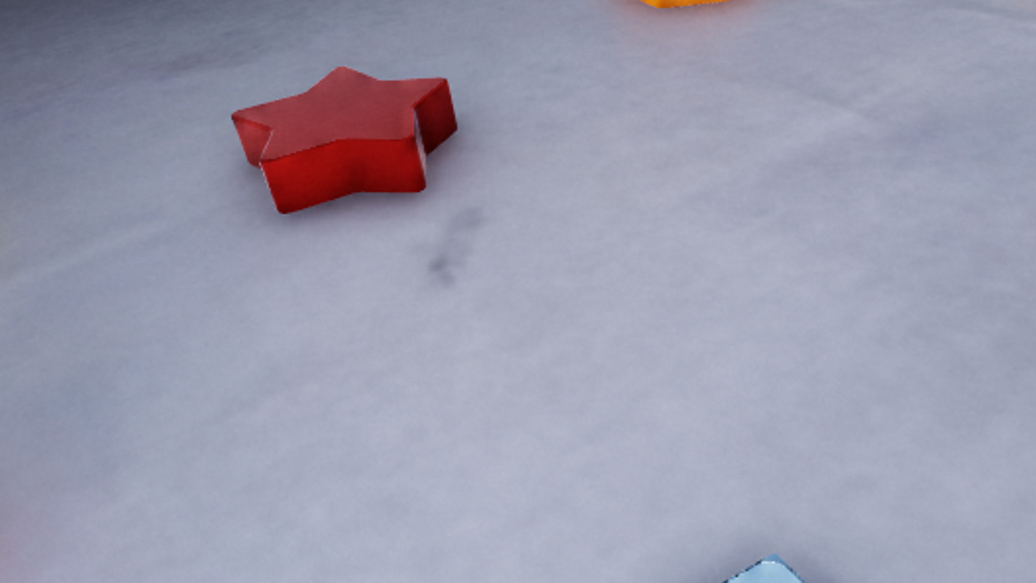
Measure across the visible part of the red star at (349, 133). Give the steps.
Actual size: about 6.2 cm
Opposite edges: (243, 151), (455, 116)
Apparent size = sqrt((455 - 243)^2 + (151 - 116)^2) = 215 px
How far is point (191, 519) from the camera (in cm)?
16.6
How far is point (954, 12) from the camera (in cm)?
30.5
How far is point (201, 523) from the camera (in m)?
0.17
